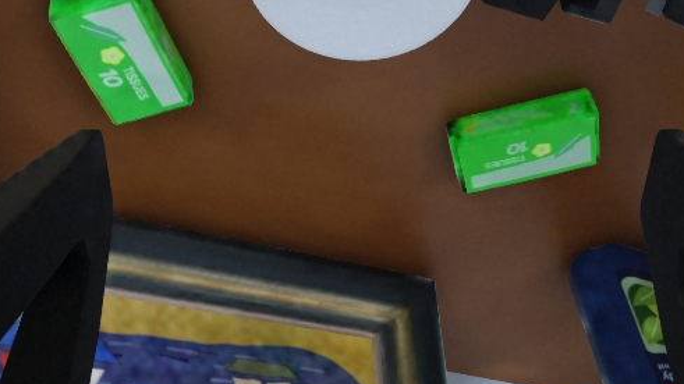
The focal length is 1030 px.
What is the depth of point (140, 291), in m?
0.622
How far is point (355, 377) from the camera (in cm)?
65.9
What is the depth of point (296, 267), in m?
0.665
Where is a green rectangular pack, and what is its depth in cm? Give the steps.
Location: (116, 11)
Opposite edges: (79, 70), (164, 26)
Apparent size = sqrt((164 - 79)^2 + (70 - 26)^2) = 96 px
Real size: about 4.7 cm
Distance = focal length * real size / apparent size = 1030 * 4.7 / 96 = 50.4 cm
